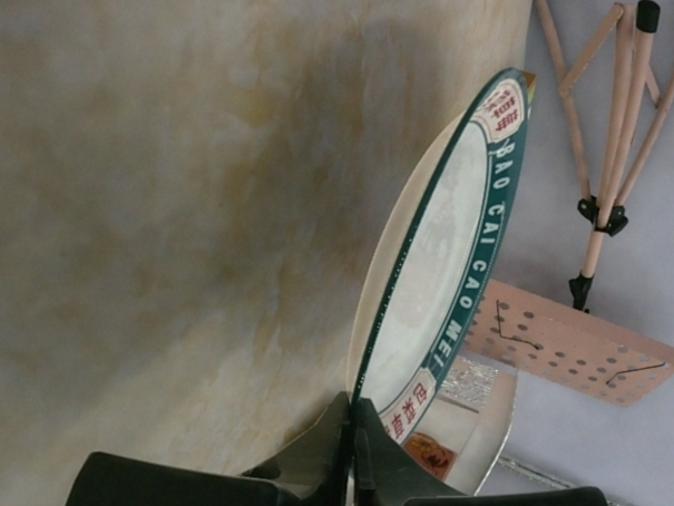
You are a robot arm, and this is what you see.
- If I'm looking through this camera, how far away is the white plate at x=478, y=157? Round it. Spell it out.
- eight inches
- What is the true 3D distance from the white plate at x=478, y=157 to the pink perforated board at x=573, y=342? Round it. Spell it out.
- twenty-one inches
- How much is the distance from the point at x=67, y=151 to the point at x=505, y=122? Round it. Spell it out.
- seven inches
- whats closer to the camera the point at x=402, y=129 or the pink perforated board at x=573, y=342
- the point at x=402, y=129
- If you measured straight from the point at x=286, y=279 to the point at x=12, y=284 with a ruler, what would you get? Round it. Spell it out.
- five inches
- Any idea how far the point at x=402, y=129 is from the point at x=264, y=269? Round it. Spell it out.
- five inches
